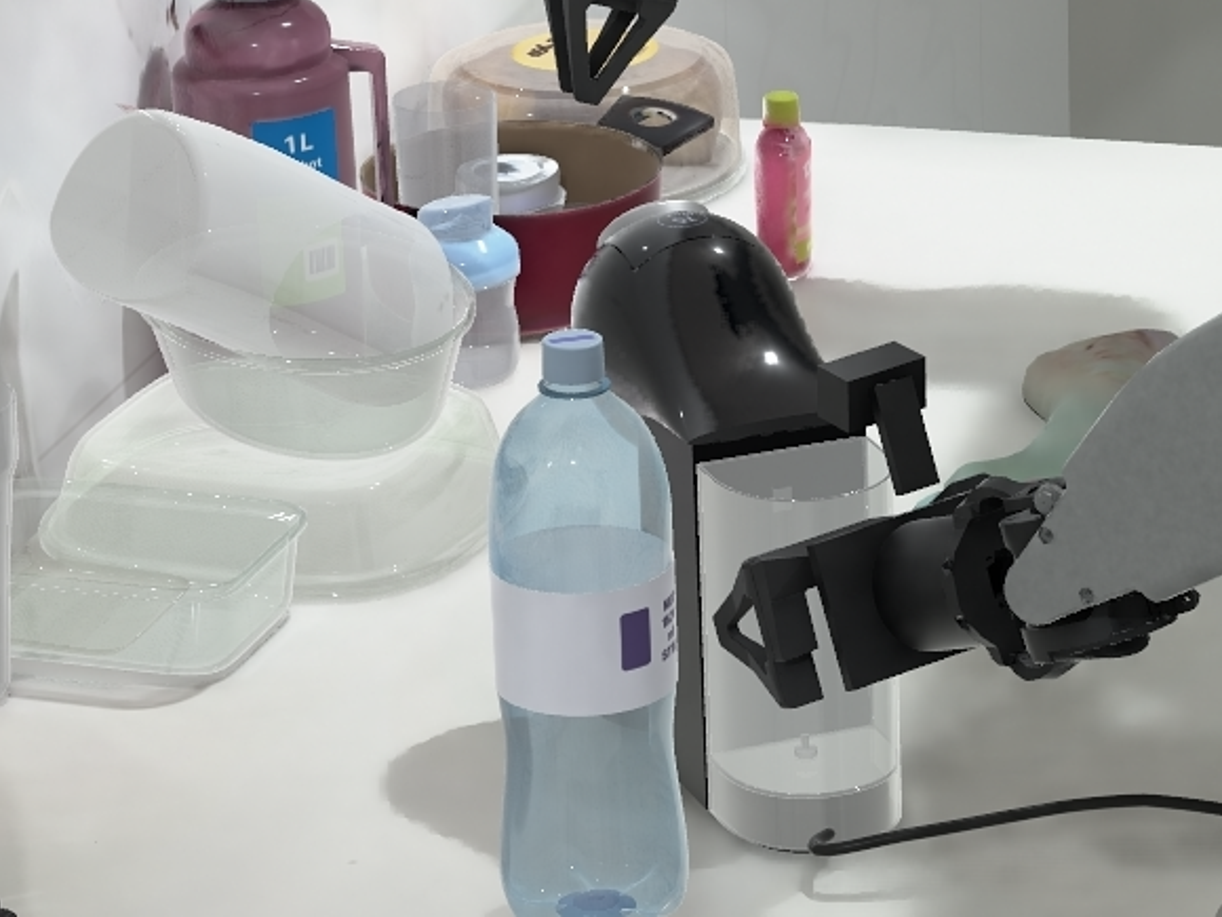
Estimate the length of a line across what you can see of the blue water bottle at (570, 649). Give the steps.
Actual size ≈ 8.4 cm
Edges: (493, 652), (675, 645)
Size in the image = √((675 − 493)² + (652 − 645)²) = 182 px
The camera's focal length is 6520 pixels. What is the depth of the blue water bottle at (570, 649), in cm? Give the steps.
Depth = focal length × actual size / size in the image = 6520 × 8.4 / 182 = 300.9 cm
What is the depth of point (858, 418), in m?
2.793
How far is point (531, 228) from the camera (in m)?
3.764
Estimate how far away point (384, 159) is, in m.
3.679
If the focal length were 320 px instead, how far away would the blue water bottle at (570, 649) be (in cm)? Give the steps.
Depth = focal length × actual size / size in the image = 320 × 8.4 / 182 = 14.8 cm
